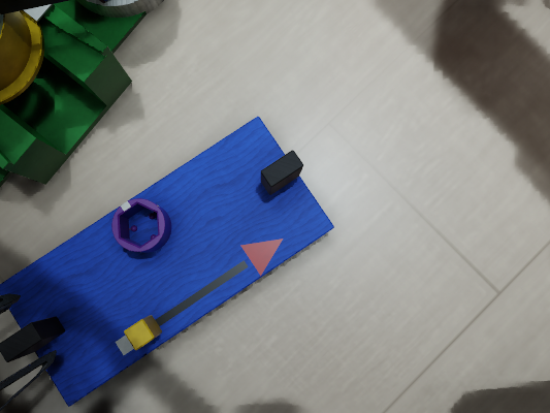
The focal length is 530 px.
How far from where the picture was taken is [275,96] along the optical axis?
0.446m

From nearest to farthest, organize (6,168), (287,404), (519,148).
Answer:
1. (6,168)
2. (287,404)
3. (519,148)

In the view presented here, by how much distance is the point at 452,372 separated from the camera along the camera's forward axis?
0.426 metres

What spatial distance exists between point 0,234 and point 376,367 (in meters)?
0.323

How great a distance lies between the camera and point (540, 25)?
459mm

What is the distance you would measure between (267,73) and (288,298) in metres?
0.189

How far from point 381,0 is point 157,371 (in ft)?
1.187

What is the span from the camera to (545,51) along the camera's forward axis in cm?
45.6

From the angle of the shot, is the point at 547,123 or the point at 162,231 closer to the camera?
the point at 162,231

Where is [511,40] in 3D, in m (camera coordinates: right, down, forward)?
(0.202, -0.142, 0.457)

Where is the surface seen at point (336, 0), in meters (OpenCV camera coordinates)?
(0.053, -0.177, 0.457)

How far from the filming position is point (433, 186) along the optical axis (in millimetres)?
441

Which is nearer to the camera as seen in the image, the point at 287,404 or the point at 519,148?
the point at 287,404

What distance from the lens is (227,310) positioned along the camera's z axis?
426 millimetres

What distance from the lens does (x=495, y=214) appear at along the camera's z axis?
1.444 ft

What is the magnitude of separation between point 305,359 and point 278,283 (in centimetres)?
6.4

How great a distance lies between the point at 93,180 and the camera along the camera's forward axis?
0.435 metres
